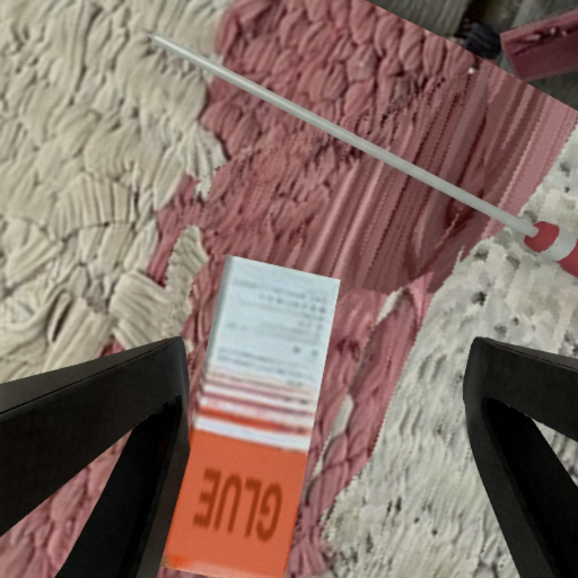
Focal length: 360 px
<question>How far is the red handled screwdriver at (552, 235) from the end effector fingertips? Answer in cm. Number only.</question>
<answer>10.9</answer>
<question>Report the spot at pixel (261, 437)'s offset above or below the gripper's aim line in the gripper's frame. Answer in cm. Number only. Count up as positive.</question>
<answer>-4.2</answer>
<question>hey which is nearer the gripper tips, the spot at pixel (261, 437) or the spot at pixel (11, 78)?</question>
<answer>spot at pixel (261, 437)</answer>
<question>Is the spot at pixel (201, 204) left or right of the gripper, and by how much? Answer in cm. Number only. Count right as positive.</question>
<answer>-4.0</answer>
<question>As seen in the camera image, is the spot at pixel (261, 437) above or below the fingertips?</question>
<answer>below</answer>
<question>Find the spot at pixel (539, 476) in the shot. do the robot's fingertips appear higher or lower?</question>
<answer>higher</answer>
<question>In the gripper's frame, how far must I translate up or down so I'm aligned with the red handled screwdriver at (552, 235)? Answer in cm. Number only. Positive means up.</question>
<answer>1.2</answer>
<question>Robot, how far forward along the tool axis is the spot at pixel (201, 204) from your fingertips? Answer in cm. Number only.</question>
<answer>7.5</answer>
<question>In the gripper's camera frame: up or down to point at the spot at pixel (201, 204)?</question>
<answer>up</answer>
